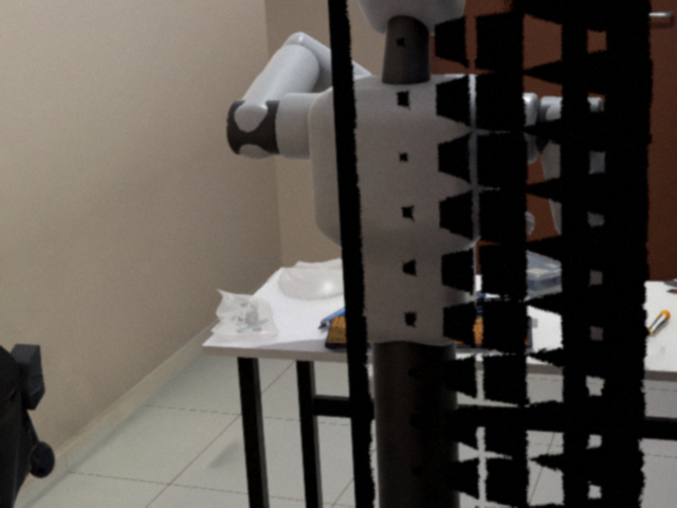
Prompt: What distance separates the spot at (553, 406) from the camera (meters)? Return JSON.
Response: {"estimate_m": 1.47}

Prompt: the camera and the spot at (290, 137) less than 4 meters apart? Return JSON.
Response: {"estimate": true}

Prompt: Next, the distance between the spot at (610, 441) and the spot at (238, 127). (in meters) Return JSON.
Response: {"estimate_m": 0.78}

Prompt: What distance is the spot at (17, 407) from the camera at (meters)? Return JSON.
Response: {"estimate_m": 2.50}

Prompt: Which is farther away in this picture, the spot at (610, 441) or the spot at (399, 312)? Return JSON.
Response: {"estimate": "spot at (399, 312)"}

Prompt: Please estimate how far the spot at (553, 406) lies from the spot at (290, 137). (in meters) Return JSON.
Response: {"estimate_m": 0.65}

Prompt: Give me the range from the camera to the spot at (451, 315). (in meters) Return JSON.
Response: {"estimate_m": 1.48}

